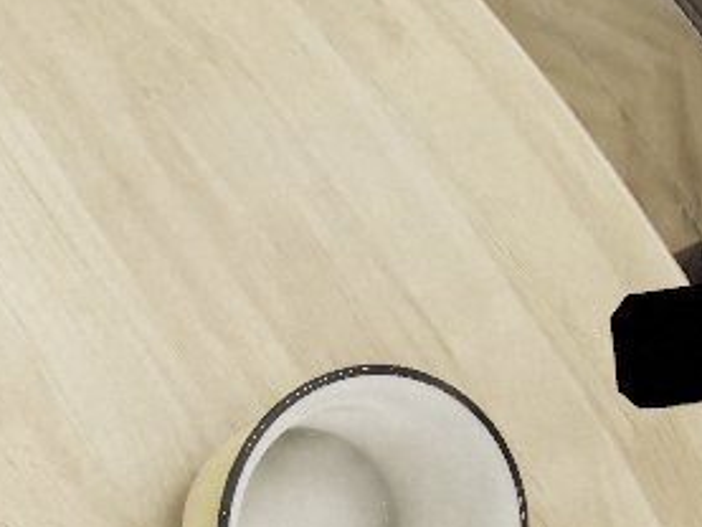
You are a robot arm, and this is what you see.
distance from camera to the spot at column 644, row 475 (cm) = 33.9
closer to viewer the spot at column 660, row 330 vs the spot at column 87, row 285 = spot at column 660, row 330
depth to the spot at column 465, row 317 (cm) = 32.4
nearer the camera, the spot at column 693, row 165 or the spot at column 343, row 267 = spot at column 343, row 267
the spot at column 399, row 437 distance from viewpoint (cm) = 23.9
